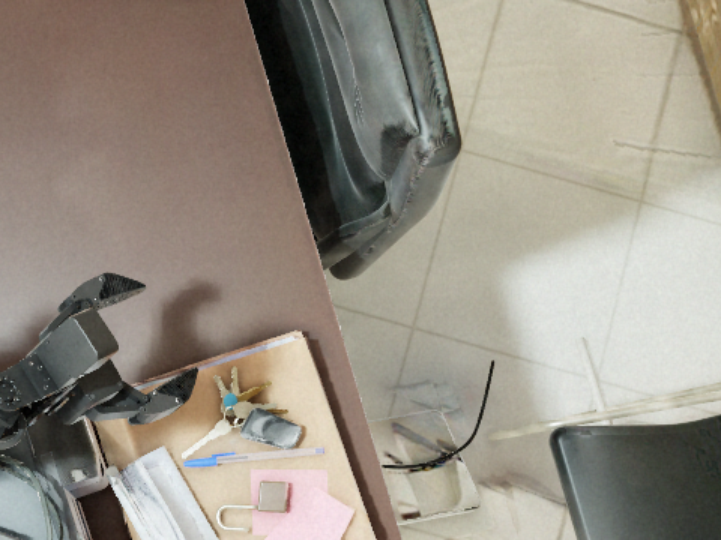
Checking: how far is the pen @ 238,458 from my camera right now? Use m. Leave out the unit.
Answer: 1.88
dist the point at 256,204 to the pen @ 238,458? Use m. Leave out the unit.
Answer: 0.30
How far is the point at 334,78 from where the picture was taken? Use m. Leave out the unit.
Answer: 2.00
